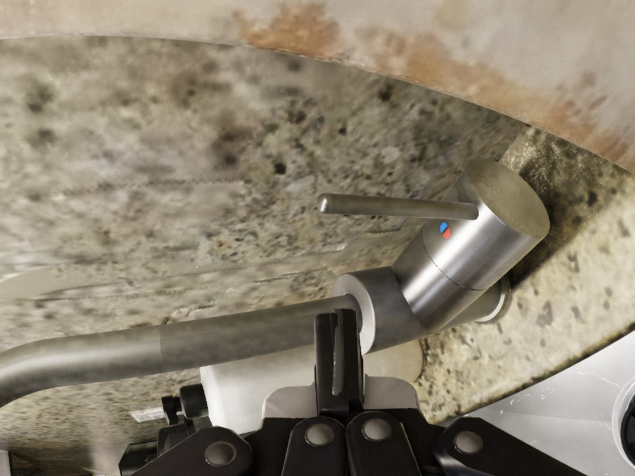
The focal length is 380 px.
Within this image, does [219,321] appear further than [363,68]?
Yes

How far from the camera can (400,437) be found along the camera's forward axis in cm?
6.4

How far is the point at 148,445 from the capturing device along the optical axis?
624 mm

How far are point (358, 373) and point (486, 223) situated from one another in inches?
3.40

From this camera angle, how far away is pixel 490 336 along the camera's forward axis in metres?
0.23

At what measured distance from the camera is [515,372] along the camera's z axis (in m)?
0.21

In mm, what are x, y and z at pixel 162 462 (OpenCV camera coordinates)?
(-28, 41, 57)

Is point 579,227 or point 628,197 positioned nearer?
point 628,197

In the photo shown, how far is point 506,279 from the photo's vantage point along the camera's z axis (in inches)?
8.55

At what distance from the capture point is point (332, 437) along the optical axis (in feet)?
0.21

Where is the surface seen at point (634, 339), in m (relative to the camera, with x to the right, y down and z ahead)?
(0.284, 0.088, 0.247)

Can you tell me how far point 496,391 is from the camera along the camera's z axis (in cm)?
22.8

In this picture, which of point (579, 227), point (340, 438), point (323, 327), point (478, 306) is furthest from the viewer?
point (478, 306)

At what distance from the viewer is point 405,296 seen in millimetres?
186

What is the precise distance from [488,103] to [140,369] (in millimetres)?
156

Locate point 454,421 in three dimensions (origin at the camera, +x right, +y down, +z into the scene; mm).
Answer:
(28, 37, 66)

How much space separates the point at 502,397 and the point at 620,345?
0.15 m

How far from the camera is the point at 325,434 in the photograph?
65mm

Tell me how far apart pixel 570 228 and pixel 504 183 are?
6.5 cm

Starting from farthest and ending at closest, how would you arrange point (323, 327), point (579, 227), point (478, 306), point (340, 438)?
point (478, 306) > point (579, 227) > point (323, 327) > point (340, 438)

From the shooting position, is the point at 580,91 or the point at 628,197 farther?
the point at 628,197

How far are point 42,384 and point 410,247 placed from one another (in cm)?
18.3
